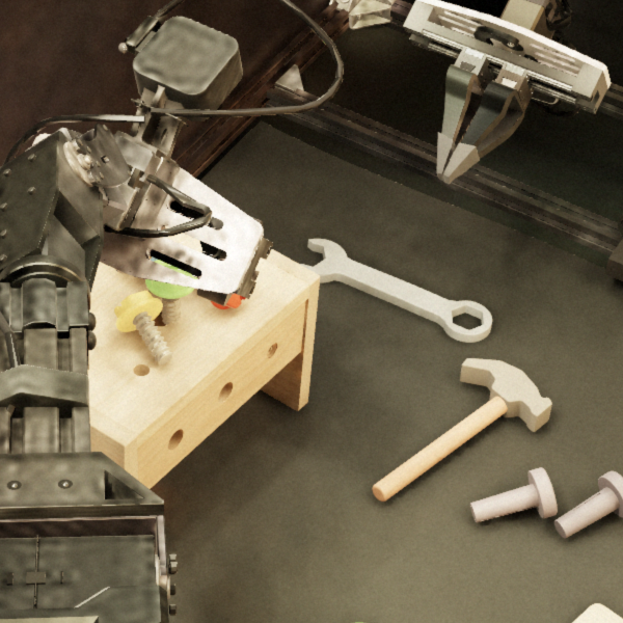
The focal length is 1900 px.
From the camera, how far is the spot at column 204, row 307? 1.27 metres
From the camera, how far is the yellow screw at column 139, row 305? 1.22 metres
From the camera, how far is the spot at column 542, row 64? 1.35 metres
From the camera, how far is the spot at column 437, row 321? 1.46 metres
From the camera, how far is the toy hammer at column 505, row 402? 1.38 metres
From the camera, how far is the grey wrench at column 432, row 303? 1.46 metres
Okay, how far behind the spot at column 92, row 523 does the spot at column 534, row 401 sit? 0.63 metres
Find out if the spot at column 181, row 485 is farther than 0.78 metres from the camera yes
